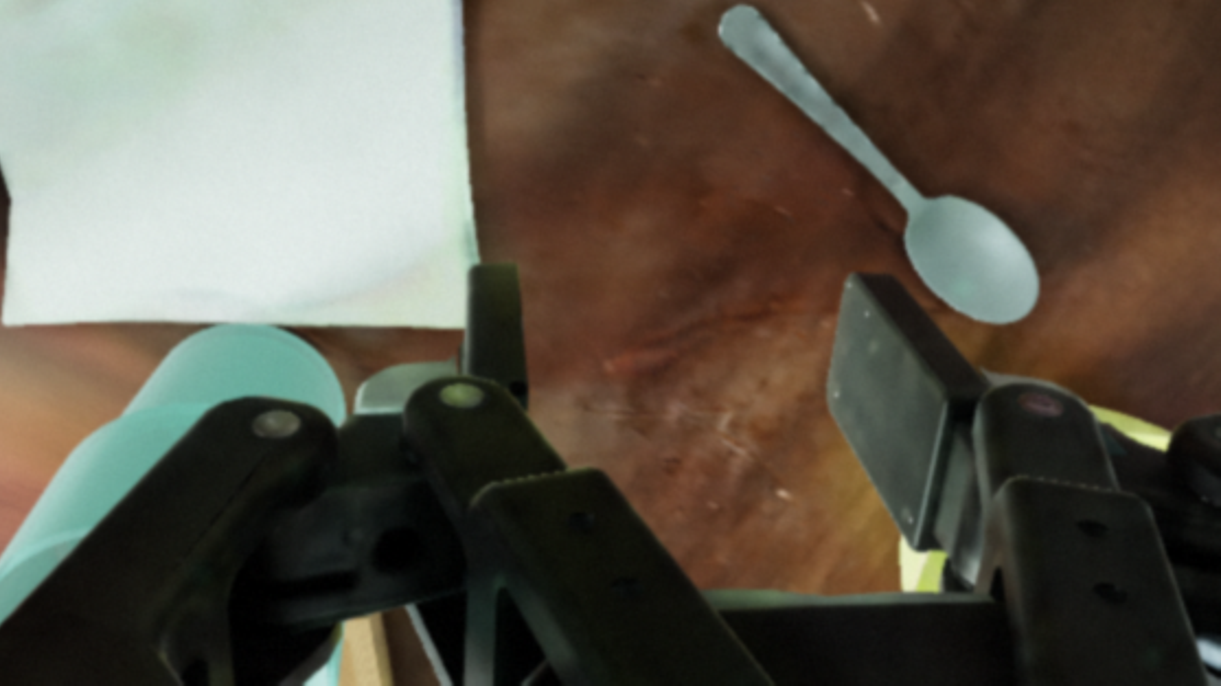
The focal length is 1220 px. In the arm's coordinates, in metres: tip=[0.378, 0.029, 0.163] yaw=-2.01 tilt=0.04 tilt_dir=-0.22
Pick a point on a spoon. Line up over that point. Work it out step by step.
Spoon: at (980, 272)
Spot straight below the gripper: (563, 55)
Error right in the picture ≈ 0.138 m
Error up in the picture ≈ -0.063 m
Picture right, in the arm's axes = (cos(yaw), sin(yaw)) = (cos(-2.01), sin(-2.01)) = (-0.425, -0.905)
Picture up, in the arm's axes = (-sin(yaw), cos(yaw)) = (0.905, -0.425)
Move = error right · picture right + error up · picture up = 0.138 · (-0.425, -0.905) + (-0.063) · (0.905, -0.425) = (-0.116, -0.098) m
Target = tip + move = (0.378, 0.029) + (-0.116, -0.098) = (0.262, -0.069) m
Distance to move = √((-0.116)² + (-0.098)²) = 0.152 m
Lined up before moving (within 0.02 m)? 0.152 ≥ 0.02, so no
